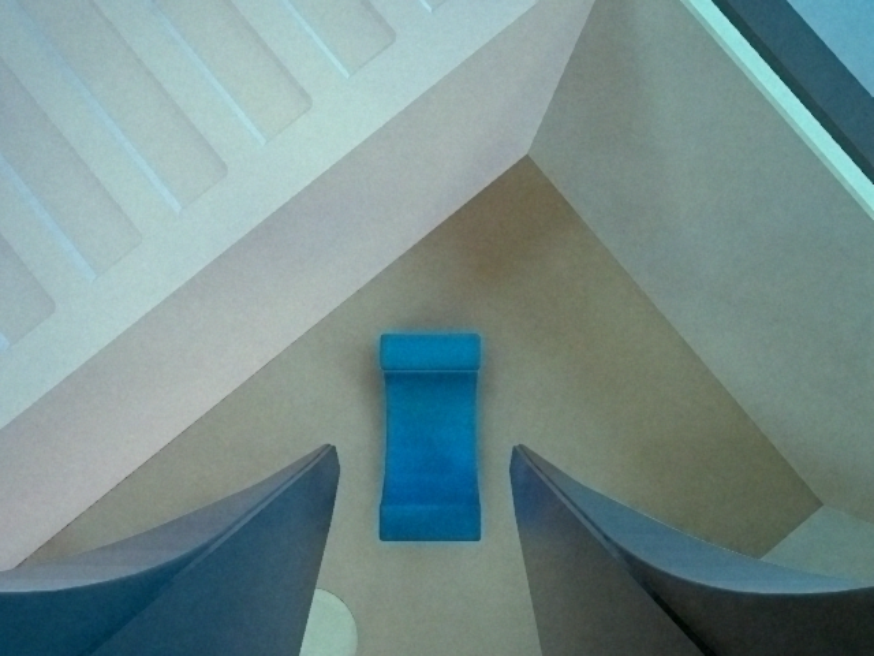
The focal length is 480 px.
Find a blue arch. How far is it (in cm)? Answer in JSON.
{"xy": [421, 414], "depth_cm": 15.8}
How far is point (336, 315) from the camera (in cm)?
17.1
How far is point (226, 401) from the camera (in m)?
0.170
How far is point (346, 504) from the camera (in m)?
0.168
